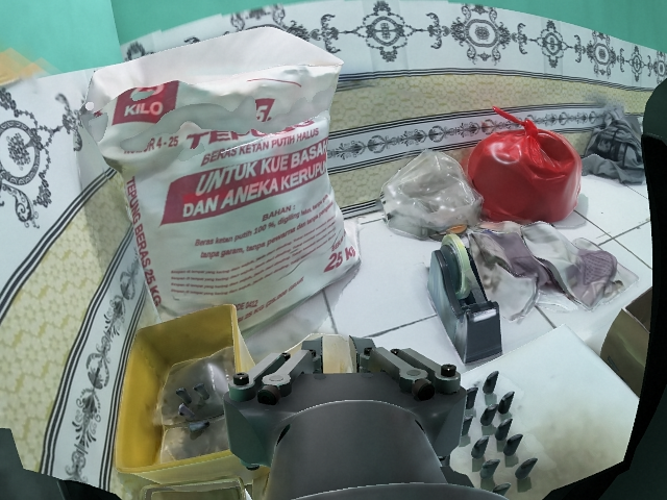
**Question:** Do you think point 372,411 or point 227,123 is closer to the camera? Use a full sentence.
**Answer:** Between point 372,411 and point 227,123, the one more in the foreground is point 372,411.

**Question:** How far into the scene is the white flour sack at 228,114, counting from the camera? Use a full sentence.
**Answer:** The distance between the lens and the white flour sack at 228,114 is 360 millimetres.

**Question:** Roughly how far is the crumpled packaging at 577,261 from the red plastic bag at 514,168 in the actual scene? Use a full sentence.
**Answer:** The crumpled packaging at 577,261 and the red plastic bag at 514,168 sit about 227 millimetres from each other.

**Question:** Distance of the crumpled packaging at 577,261 from the lens? Use a full sentence.
**Answer:** The z-distance from the camera to the crumpled packaging at 577,261 is 475 millimetres.

**Question:** From this vantage point, how far off is point 152,427? Use a full sentence.
**Answer:** The z-distance from the camera to point 152,427 is 332 millimetres.

**Question:** What's the as-the-crow-flies distance from the black tape dispenser at 463,311 to the white flour sack at 228,114? Use a full sentence.
**Answer:** The distance from the black tape dispenser at 463,311 to the white flour sack at 228,114 is 392 millimetres.

**Question:** Tell me how far it is between point 275,59 and point 459,179. Use a full sentence.
**Answer:** The distance of point 275,59 from point 459,179 is about 444 millimetres.

